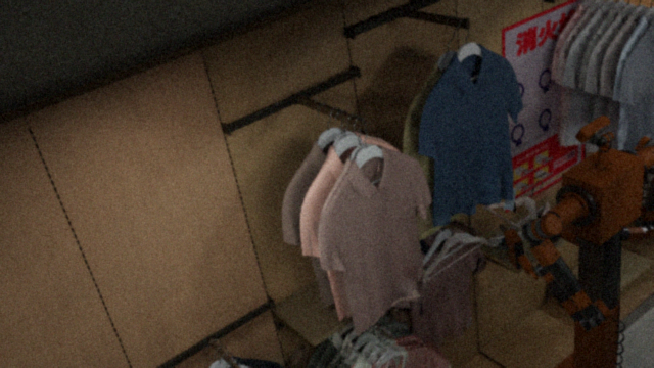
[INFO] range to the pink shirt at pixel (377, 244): 2.4m.
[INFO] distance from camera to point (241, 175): 2.5m.
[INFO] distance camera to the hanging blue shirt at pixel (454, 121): 2.5m.
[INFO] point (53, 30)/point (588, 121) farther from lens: Point (588, 121).
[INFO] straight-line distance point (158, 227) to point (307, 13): 0.9m.
